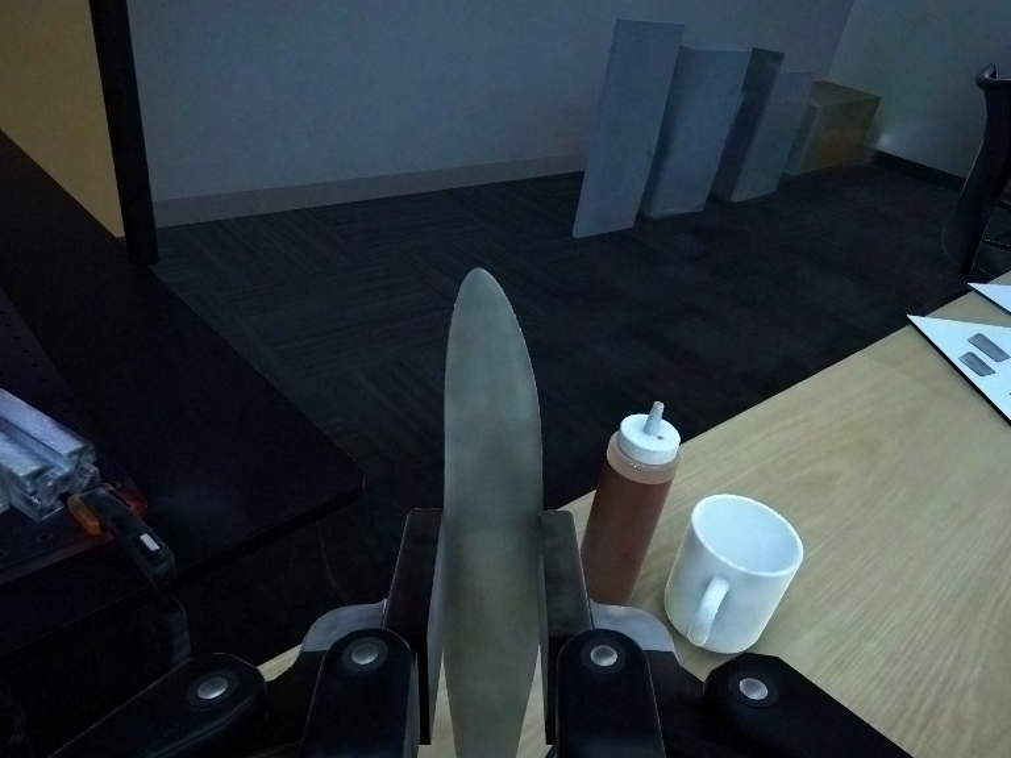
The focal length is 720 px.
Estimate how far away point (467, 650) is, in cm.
14.8
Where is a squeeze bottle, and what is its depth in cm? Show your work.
Location: (632, 504)
Endpoints: (589, 511), (654, 532)
Size in the image = √((654 - 589)² + (532 - 511)²) = 68 px
True size ≈ 4.7 cm
Distance from the camera = focal length × true size / size in the image = 720 × 4.7 / 68 = 49.8 cm
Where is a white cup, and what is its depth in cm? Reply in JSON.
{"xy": [751, 577], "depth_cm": 47.4}
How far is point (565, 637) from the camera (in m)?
0.104
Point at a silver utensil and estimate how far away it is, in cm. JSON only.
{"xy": [502, 653], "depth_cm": 14.8}
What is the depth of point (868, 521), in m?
0.675
